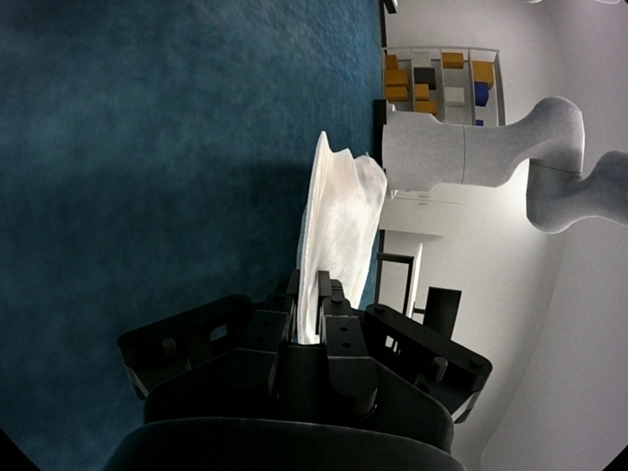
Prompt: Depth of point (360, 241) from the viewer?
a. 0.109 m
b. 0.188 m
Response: b

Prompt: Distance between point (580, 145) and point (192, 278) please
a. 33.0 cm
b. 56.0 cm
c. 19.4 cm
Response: b

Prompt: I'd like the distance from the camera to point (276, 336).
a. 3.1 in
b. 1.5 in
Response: a

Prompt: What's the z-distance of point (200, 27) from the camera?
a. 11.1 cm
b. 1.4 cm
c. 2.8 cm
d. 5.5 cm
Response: a

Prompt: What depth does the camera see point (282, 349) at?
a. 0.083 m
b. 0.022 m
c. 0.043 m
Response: a

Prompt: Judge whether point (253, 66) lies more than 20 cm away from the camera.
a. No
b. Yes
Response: a

